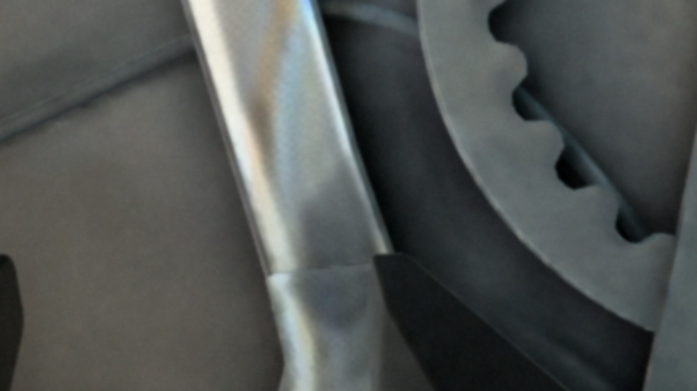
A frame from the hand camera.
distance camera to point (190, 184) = 13.6 cm
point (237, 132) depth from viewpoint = 12.9 cm
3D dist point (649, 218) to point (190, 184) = 7.2 cm
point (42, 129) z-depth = 13.5 cm
